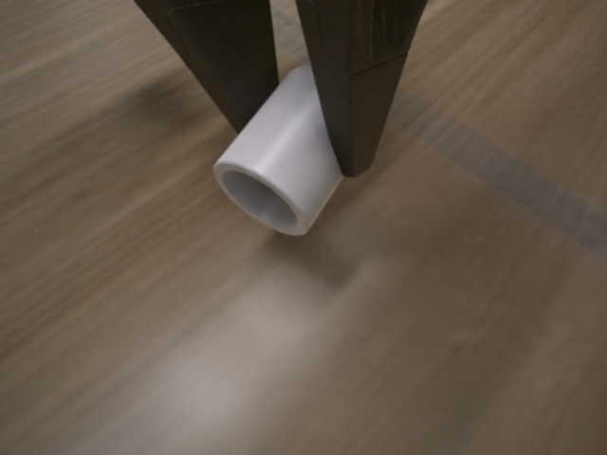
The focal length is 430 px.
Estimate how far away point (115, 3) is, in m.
0.25
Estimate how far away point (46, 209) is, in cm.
17.3
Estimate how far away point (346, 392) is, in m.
0.14
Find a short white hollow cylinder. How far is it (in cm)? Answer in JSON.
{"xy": [268, 181], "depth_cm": 11.3}
